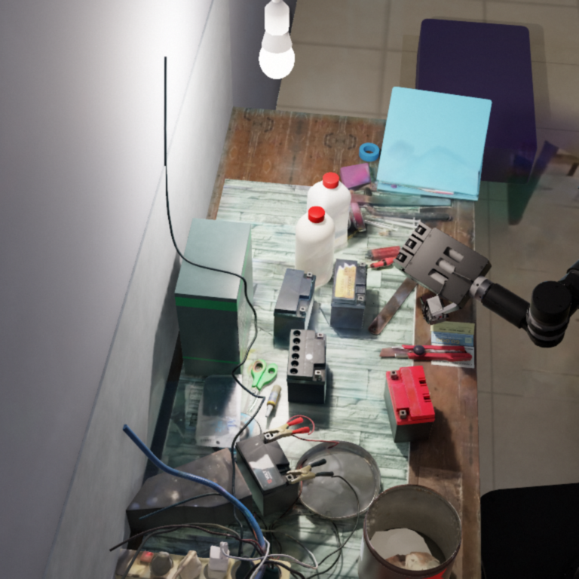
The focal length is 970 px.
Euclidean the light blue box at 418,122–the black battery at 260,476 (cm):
99
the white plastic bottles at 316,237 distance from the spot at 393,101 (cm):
51
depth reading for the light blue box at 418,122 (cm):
228
